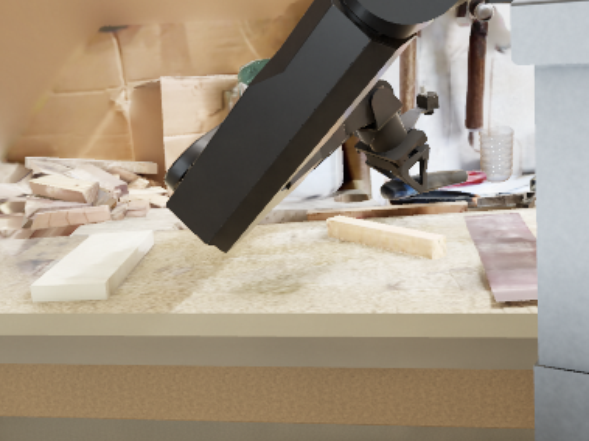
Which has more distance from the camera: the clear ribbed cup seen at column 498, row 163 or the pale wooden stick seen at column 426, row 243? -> the clear ribbed cup
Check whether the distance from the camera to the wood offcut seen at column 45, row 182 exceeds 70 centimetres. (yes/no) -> yes
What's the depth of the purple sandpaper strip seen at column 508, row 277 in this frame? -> approx. 88.6 centimetres
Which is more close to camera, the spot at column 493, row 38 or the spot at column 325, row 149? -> the spot at column 325, row 149
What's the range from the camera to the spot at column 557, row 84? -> approx. 44.8 centimetres
